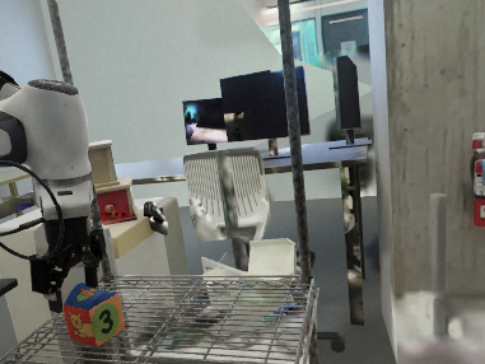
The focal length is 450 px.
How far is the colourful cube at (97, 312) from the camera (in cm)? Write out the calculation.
Physical span: about 10.7 cm
Edges: (66, 319), (122, 307)
Apparent span = sqrt((122 - 66)^2 + (319 - 307)^2) = 57 px
Distance = focal length * physical span / apparent span = 450 * 10.7 / 57 = 84.5 cm
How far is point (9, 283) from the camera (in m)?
1.139
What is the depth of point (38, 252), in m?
1.295
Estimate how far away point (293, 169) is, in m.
0.914
